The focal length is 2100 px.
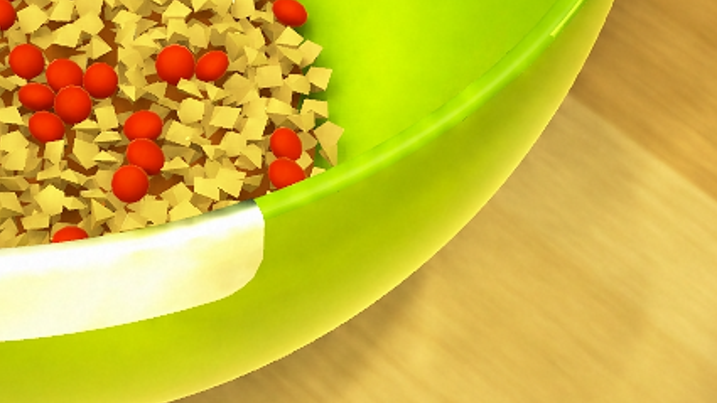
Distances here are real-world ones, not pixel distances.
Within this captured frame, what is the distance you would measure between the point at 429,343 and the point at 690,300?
0.141ft

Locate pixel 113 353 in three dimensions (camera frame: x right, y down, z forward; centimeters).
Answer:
(-2.8, 1.8, 24.4)

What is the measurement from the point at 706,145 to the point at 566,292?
40 millimetres

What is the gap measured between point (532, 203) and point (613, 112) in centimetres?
2.5

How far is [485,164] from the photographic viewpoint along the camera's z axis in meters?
0.257

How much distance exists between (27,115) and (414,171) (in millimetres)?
106

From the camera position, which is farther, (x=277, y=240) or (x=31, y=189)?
(x=31, y=189)

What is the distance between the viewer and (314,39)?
0.350 meters

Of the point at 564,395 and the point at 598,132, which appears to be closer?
the point at 564,395

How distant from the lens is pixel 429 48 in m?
0.335

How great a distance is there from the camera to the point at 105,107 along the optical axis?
32.8cm

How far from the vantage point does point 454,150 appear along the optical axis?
247mm

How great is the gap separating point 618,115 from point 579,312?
0.041 metres

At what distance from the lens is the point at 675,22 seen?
0.372 m

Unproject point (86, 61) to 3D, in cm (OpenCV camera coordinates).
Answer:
(-4.4, -2.3, 33.7)

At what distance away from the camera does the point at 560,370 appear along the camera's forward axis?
32.8 cm

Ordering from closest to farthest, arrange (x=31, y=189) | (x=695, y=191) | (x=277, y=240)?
(x=277, y=240), (x=31, y=189), (x=695, y=191)

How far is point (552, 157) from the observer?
353 mm

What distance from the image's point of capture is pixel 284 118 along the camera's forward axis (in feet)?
1.095

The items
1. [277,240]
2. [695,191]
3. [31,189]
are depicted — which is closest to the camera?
[277,240]

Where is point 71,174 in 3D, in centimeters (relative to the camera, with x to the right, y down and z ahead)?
(-4.4, -0.4, 32.1)

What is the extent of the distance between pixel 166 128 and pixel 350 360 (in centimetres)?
4.6

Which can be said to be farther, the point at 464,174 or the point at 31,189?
the point at 31,189
